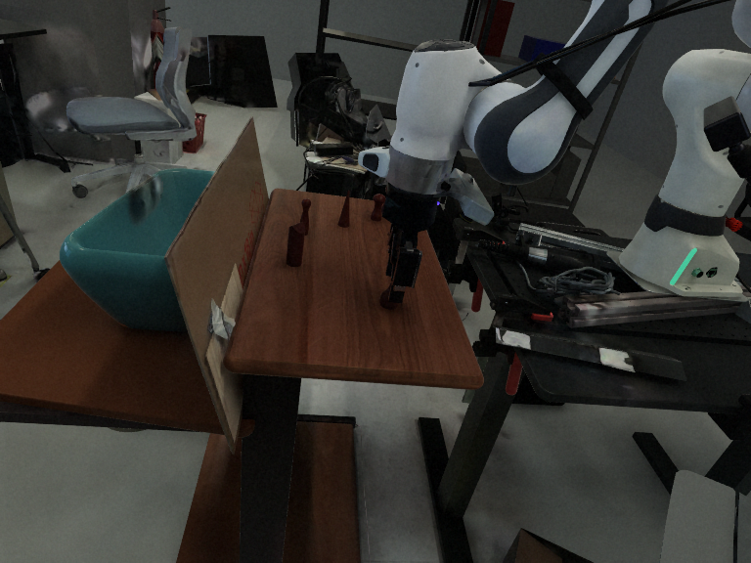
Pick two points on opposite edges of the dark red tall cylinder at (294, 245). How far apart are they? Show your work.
Actual span ≈ 7.6 cm
Opposite edges: (293, 266), (297, 223)
Apparent span = sqrt((297 - 293)^2 + (266 - 223)^2) = 43 px
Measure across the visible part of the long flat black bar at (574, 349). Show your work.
Actual span ≈ 29.0 cm
Opposite edges: (495, 335), (683, 370)
Apparent span = sqrt((683 - 495)^2 + (370 - 335)^2) = 191 px
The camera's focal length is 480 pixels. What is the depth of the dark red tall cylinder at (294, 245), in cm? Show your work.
Depth = focal length * actual span / apparent span = 480 * 7.6 / 43 = 84.8 cm
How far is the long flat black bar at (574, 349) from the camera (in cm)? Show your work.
Depth = focal length * actual span / apparent span = 480 * 29.0 / 191 = 72.9 cm
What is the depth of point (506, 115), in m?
0.511
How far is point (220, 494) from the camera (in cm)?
119.0
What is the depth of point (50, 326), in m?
0.792
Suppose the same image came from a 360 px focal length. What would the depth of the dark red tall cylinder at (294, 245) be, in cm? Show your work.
Depth = focal length * actual span / apparent span = 360 * 7.6 / 43 = 63.6 cm
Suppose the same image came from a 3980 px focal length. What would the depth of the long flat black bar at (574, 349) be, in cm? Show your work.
Depth = focal length * actual span / apparent span = 3980 * 29.0 / 191 = 604.3 cm
